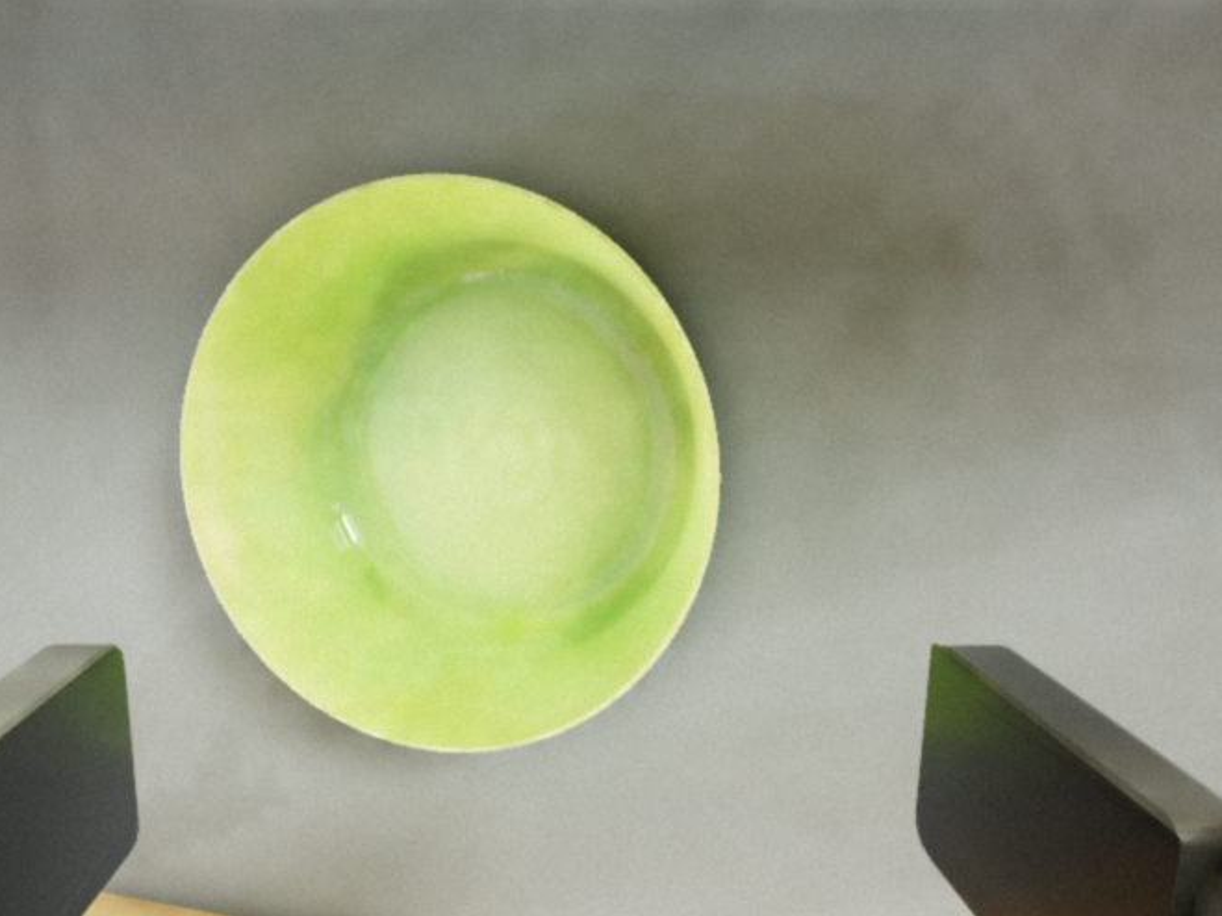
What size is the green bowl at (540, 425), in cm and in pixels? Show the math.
Actual size ≈ 12.4 cm
Edges: (449, 174), (449, 752)
Size in pixels = 752 − 174 = 578 px
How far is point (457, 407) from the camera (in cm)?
25.6
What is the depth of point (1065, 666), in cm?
22.6
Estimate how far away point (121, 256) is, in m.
0.277
